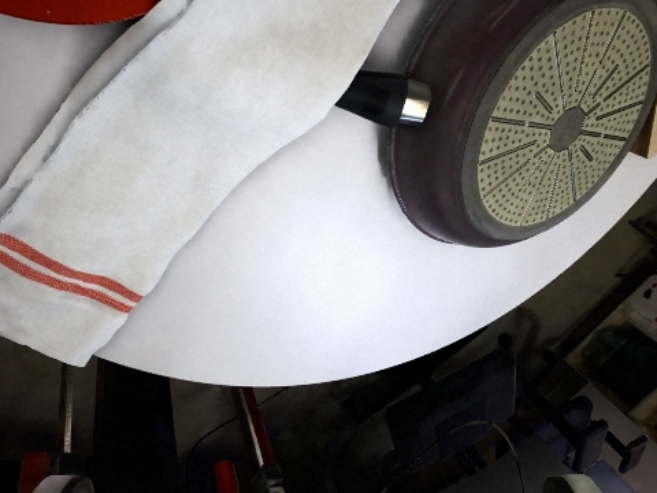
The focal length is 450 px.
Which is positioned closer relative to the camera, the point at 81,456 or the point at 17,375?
the point at 81,456

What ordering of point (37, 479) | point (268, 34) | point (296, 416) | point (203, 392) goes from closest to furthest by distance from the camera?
point (268, 34), point (37, 479), point (203, 392), point (296, 416)

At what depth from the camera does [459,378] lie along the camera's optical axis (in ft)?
4.541

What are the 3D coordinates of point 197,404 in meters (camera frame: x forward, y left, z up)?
(1.584, 0.463, -0.561)

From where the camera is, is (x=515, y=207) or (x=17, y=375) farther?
(x=17, y=375)

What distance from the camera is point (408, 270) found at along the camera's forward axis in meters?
0.536

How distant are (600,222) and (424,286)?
0.932 feet

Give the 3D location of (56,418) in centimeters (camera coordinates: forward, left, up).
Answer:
(138.3, 84.2, -53.3)

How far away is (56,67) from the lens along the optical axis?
30.0 cm

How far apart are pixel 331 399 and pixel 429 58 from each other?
170.0 centimetres

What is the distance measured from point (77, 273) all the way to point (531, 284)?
57.7 cm

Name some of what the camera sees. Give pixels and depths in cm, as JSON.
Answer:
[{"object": "white towel", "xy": [34, 289], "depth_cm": 36.7}]

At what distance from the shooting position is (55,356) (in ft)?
1.323

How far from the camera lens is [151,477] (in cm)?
51.9

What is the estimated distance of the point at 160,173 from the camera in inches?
14.10

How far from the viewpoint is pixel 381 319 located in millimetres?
565

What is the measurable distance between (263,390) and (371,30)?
5.038ft

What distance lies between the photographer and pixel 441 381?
1396mm
